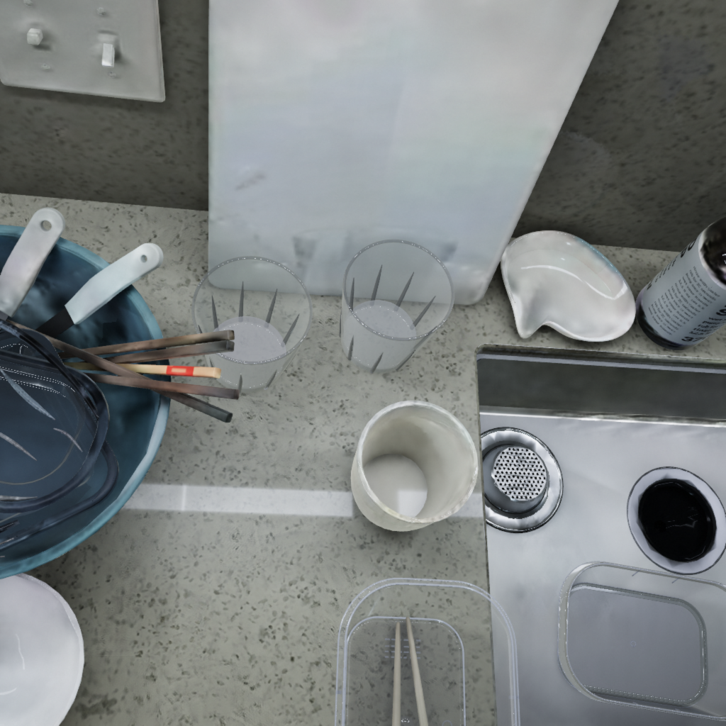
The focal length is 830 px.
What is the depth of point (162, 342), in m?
0.581
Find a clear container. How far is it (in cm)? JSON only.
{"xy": [630, 652], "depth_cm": 83.2}
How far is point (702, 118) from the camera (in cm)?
64.6
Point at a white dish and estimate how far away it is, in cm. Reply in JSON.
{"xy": [572, 275], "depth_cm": 80.2}
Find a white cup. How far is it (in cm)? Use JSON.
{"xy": [405, 463], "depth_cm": 70.1}
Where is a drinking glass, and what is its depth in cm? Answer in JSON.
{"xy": [397, 325], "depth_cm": 74.3}
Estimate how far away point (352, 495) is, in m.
0.689
